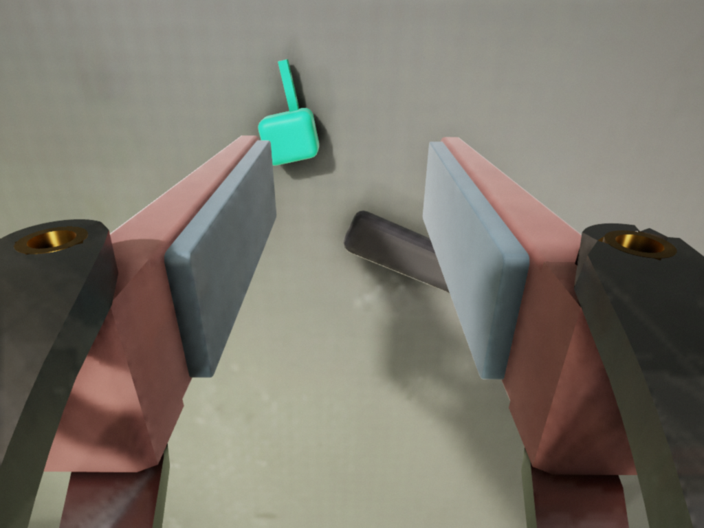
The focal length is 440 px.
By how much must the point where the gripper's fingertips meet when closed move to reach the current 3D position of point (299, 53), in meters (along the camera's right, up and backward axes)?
(-0.017, 0.050, -0.041)

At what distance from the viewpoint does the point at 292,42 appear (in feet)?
0.485

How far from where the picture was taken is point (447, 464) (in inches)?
9.48

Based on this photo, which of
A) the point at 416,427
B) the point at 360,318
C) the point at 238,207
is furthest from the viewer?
the point at 416,427

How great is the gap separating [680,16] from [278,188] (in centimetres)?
14.7

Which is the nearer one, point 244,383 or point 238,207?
point 238,207

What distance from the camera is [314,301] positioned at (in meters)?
0.194

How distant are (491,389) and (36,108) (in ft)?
0.728

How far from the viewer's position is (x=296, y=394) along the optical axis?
218 mm

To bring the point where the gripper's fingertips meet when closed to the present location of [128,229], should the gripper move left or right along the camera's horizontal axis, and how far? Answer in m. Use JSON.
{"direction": "left", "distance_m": 0.028}

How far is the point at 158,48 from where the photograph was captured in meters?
0.148

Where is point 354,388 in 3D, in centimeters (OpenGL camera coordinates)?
(0.1, -6.0, -21.6)

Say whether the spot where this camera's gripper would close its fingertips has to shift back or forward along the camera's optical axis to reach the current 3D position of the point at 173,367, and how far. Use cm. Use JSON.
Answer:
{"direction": "back", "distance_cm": 5.3}

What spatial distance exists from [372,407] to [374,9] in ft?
0.566

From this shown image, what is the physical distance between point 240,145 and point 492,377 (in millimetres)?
69

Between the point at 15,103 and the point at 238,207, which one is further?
the point at 15,103

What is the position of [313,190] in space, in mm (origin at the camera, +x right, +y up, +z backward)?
(-15, 28, -171)

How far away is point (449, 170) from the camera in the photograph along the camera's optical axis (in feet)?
0.272

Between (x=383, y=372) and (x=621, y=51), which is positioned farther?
(x=383, y=372)

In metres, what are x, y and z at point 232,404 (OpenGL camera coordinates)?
(-0.060, -0.070, -0.221)

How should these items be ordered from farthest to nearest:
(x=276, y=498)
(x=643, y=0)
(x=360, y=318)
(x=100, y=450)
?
(x=276, y=498), (x=360, y=318), (x=643, y=0), (x=100, y=450)

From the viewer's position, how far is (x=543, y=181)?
169 millimetres

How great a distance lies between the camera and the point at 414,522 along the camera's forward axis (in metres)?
0.264

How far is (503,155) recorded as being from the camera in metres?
0.165

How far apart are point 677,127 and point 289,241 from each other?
0.150 meters

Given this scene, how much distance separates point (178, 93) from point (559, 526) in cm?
16.2

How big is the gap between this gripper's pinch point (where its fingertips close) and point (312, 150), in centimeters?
4.8
